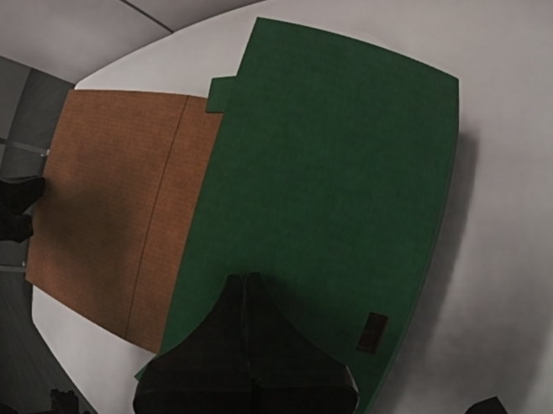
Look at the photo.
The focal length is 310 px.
Operator: Tell me the distance from the viewpoint to the surface at <404, 212>. Use centimetres. Use a full sentence.
Robot: Seen from the camera, the surface at <404, 212> lies at a depth of 11.9 cm.
Operator: From what the wrist cam shows, up or down to be dead-on the surface at <404, 212>? Use a full sentence.
Robot: From the wrist cam's viewpoint, getting the tool on the surface at <404, 212> means going up.
Operator: How far should the hand move laterally to line up with the surface at <404, 212>? Use centimetres. Use a full sentence.
Robot: Measured sideways from the fingers, the position of the surface at <404, 212> is 6.9 cm to the right.
